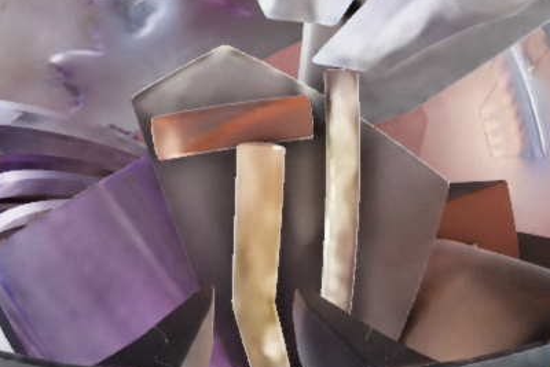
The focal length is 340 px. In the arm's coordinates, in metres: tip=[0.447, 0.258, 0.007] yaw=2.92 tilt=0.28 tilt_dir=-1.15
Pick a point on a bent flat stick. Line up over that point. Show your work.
Bent flat stick: at (260, 161)
Going straight down, the gripper lands at: (259, 284)
Error right in the image ~ -0.002 m
Error up in the image ~ 0.048 m
Image right, in the arm's axes = (cos(yaw), sin(yaw)) = (cos(2.92), sin(2.92)) = (-0.976, 0.220)
Image up, in the arm's axes = (-sin(yaw), cos(yaw)) = (-0.220, -0.976)
Move = error right * image right + error up * image up = -0.002 * (-0.976, 0.220) + 0.048 * (-0.220, -0.976) = (-0.009, -0.047) m
Goal = tip + move = (0.447, 0.258) + (-0.009, -0.047) = (0.438, 0.211) m
Length of the move = sqrt((-0.009)**2 + (-0.047)**2) = 0.048 m
Lined up to begin with (within 0.02 m)? 0.048 >= 0.02, so no
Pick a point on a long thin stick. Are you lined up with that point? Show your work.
Long thin stick: at (347, 164)
Going straight down, the gripper lands at: (259, 284)
Error right in the image ~ 0.034 m
Error up in the image ~ 0.050 m
Image right, in the arm's axes = (cos(yaw), sin(yaw)) = (cos(2.92), sin(2.92)) = (-0.976, 0.220)
Image up, in the arm's axes = (-sin(yaw), cos(yaw)) = (-0.220, -0.976)
Move = error right * image right + error up * image up = 0.034 * (-0.976, 0.220) + 0.050 * (-0.220, -0.976) = (-0.044, -0.041) m
Goal = tip + move = (0.447, 0.258) + (-0.044, -0.041) = (0.403, 0.217) m
Length of the move = sqrt((-0.044)**2 + (-0.041)**2) = 0.060 m
Lined up (within 0.02 m)? 0.060 >= 0.02, so no
